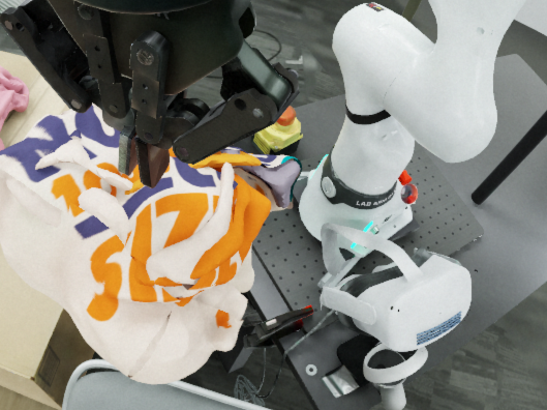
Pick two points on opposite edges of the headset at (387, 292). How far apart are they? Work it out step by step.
Physical size ≈ 12.7 cm
Edge pixels: (376, 337), (400, 247)
Size in pixels = √((400 - 376)² + (337 - 247)²) = 93 px
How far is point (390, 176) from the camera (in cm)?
71.2
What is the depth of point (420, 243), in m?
0.94
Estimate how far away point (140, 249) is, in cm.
27.1
